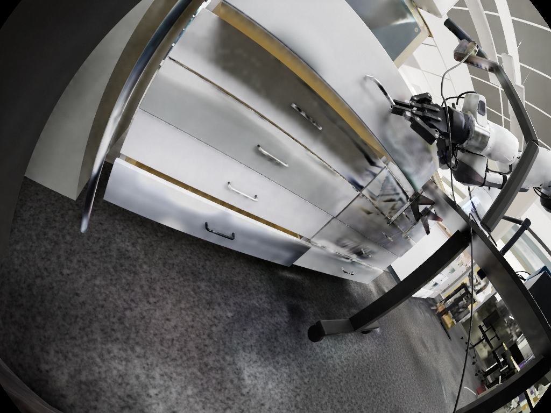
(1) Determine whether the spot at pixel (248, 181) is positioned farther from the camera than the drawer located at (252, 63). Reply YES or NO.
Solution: YES
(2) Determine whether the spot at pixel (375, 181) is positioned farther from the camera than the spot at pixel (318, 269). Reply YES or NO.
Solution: NO
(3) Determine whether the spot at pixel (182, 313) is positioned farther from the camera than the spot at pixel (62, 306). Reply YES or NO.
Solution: YES
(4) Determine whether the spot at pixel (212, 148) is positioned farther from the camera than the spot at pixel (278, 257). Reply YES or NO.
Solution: NO
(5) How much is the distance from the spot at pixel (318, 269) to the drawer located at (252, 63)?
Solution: Close to 940 millimetres.
